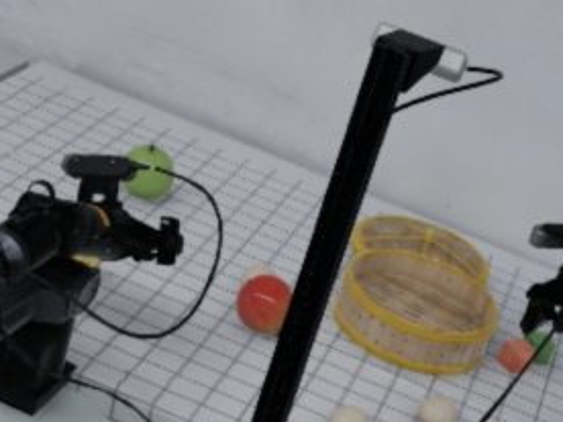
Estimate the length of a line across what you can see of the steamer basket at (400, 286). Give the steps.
Actual size ≈ 21.3 cm
Edge pixels: (340, 285), (489, 338)
Size in pixels = √((489 − 340)² + (338 − 285)²) = 158 px
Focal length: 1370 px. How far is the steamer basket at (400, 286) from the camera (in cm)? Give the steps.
Depth = focal length × actual size / size in pixels = 1370 × 21.3 / 158 = 184.7 cm
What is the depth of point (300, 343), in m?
1.344
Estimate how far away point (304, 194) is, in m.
2.201
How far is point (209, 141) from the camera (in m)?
2.274
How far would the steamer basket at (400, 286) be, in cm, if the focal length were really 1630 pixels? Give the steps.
Depth = focal length × actual size / size in pixels = 1630 × 21.3 / 158 = 219.7 cm
